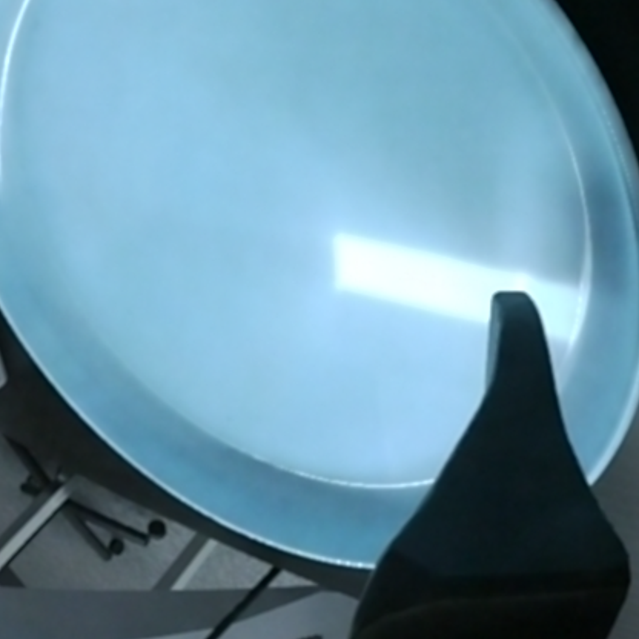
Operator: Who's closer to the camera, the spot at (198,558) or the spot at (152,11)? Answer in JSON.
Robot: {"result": "spot at (152,11)"}
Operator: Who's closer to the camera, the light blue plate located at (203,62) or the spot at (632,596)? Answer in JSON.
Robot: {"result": "light blue plate located at (203,62)"}
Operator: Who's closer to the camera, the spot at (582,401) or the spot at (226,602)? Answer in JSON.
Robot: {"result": "spot at (582,401)"}
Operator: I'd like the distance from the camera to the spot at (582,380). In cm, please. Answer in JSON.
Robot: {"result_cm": 13.2}
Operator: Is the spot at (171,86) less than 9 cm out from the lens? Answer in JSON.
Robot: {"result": false}
